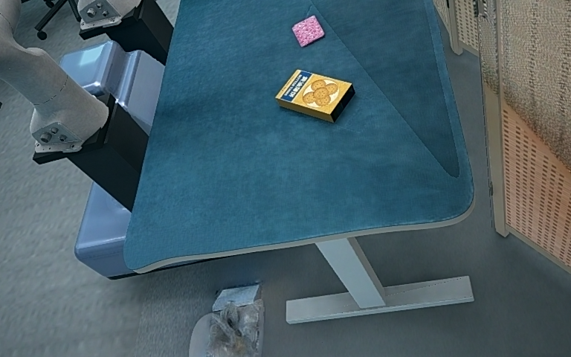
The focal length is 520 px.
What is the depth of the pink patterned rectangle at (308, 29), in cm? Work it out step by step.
Actual size ≈ 5.7 cm
Endpoints: (298, 35), (319, 24)
Size in the image = √((319 − 298)² + (35 − 24)²) = 24 px
Distance = focal length × actual size ÷ size in the image = 520 × 5.7 ÷ 24 = 123.5 cm
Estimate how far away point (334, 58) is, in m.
1.19
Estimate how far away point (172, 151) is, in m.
1.21
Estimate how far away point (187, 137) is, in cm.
122.1
